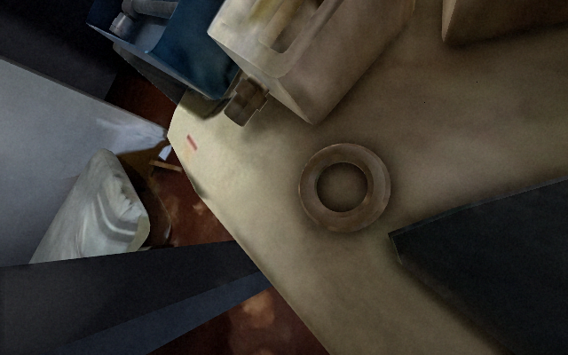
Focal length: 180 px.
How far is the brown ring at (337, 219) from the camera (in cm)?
6.8
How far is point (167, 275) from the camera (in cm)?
38.5
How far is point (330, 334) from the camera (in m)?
0.07
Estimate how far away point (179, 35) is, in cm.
9.4
